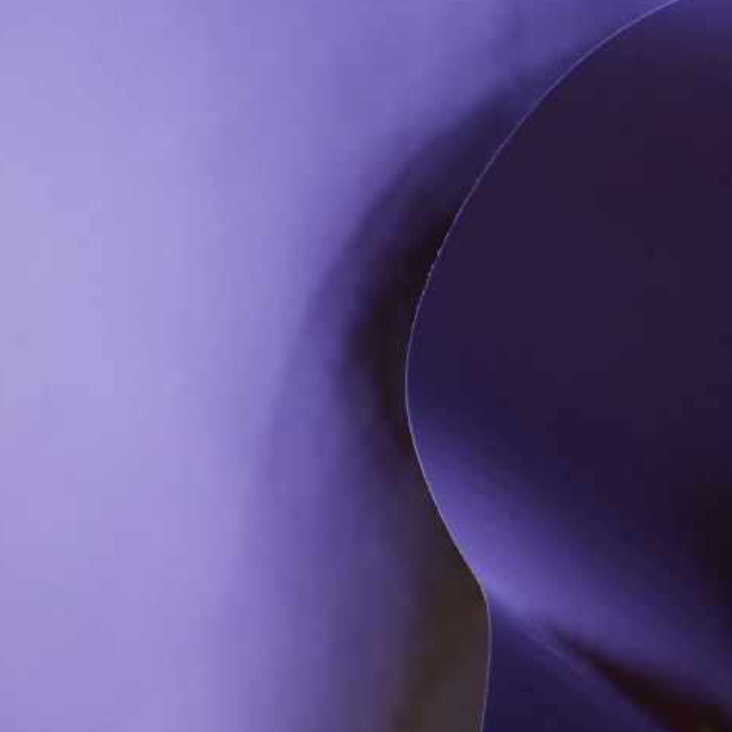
What's the camera depth reading for point (390, 349)? The distance between the lens and point (390, 349) is 351 millimeters.
Point (527, 275) or point (433, 663): which one is nearer the camera? For point (527, 275) versus point (433, 663), closer to the camera is point (527, 275).
need distance point (423, 210) to point (705, 615) Point (423, 210) and point (705, 615) sit about 136 millimeters from each other.
distance from point (390, 349) to point (527, 275)? The distance of point (390, 349) from point (527, 275) is about 90 millimeters.
I want to know how far point (356, 487) is from the camera. The range from the camera to point (356, 487) is 370 millimeters.
What's the distance to point (705, 615) from the camera position? The camera sees point (705, 615) at a depth of 241 millimeters.
